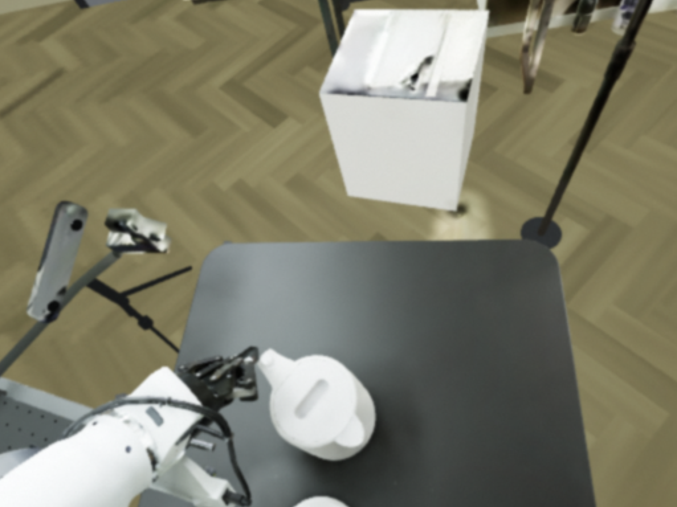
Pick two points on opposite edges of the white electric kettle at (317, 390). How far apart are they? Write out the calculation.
Actual span ≈ 12.1 cm
Edges: (291, 444), (333, 360)
Span in pixels = √((333 - 291)² + (444 - 360)²) = 94 px
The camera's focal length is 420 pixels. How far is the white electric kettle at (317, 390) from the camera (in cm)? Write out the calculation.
Distance = focal length × actual span / span in pixels = 420 × 12.1 / 94 = 54.1 cm
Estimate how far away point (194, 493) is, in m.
0.452
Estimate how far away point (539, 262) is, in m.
0.757
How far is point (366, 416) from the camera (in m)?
0.609
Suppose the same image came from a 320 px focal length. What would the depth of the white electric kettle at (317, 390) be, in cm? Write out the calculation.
Distance = focal length × actual span / span in pixels = 320 × 12.1 / 94 = 41.2 cm
